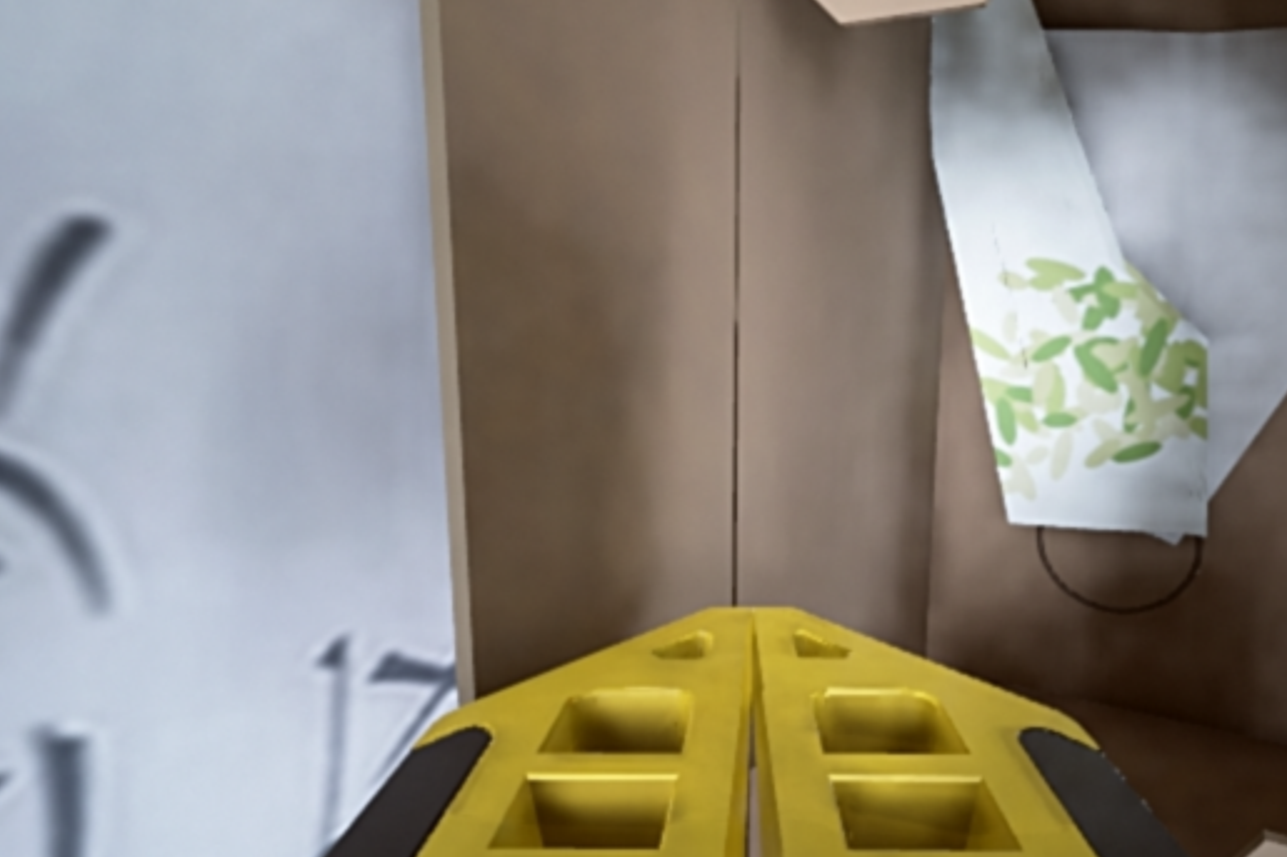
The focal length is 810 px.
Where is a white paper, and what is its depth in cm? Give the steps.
Pixel: (1230, 216)
Edges: (1103, 529), (1170, 32)
Size in the image = √((1170 − 1103)² + (529 − 32)²) = 501 px
Actual size ≈ 12.4 cm
Depth = focal length × actual size / size in the image = 810 × 12.4 / 501 = 20.0 cm
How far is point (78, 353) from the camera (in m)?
0.103
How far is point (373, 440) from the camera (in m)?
0.147
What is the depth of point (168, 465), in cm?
11.7
